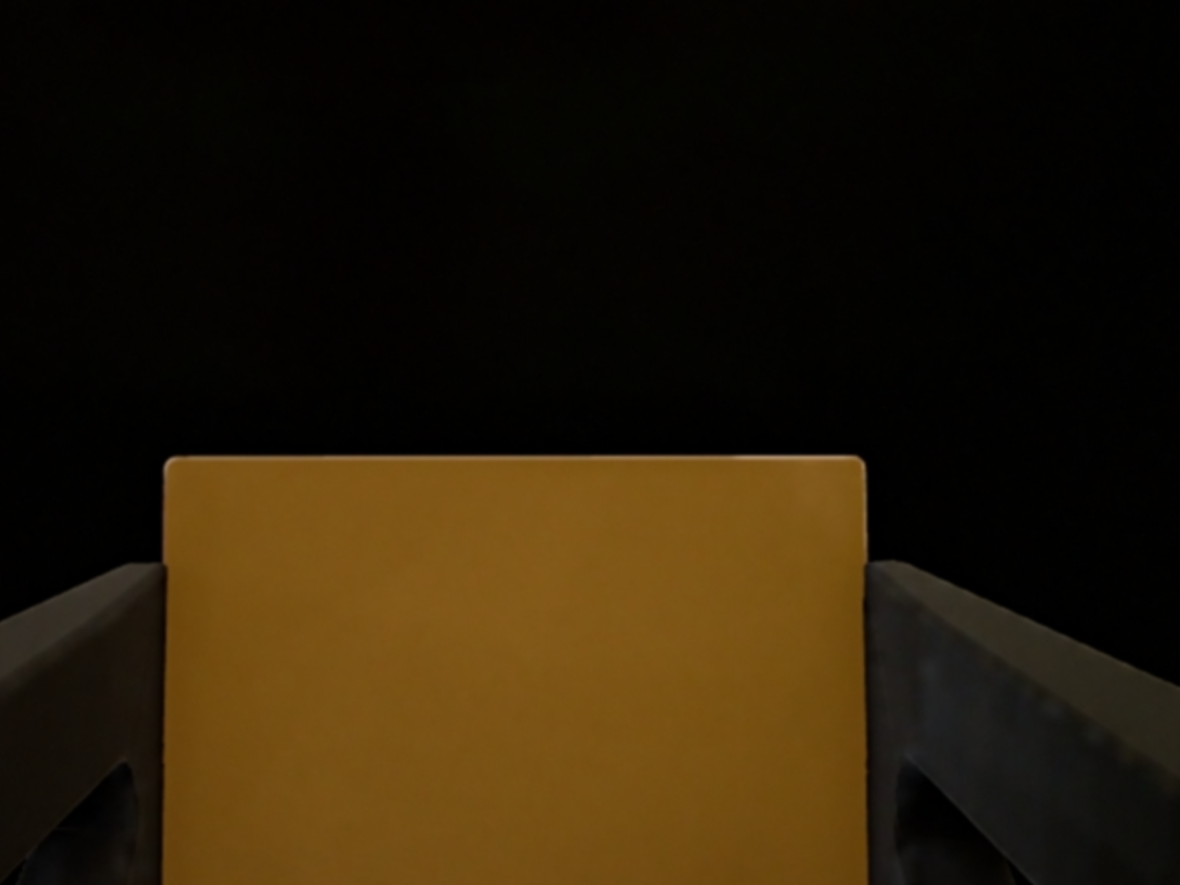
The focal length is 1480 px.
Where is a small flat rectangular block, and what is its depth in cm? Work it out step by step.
Pixel: (380, 727)
Edges: (165, 710), (863, 710)
Apparent size = 863 - 165 = 698 px
Real size ≈ 4.7 cm
Distance = focal length * real size / apparent size = 1480 * 4.7 / 698 = 10.0 cm
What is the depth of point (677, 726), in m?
0.100
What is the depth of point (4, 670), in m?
0.072
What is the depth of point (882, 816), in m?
0.095
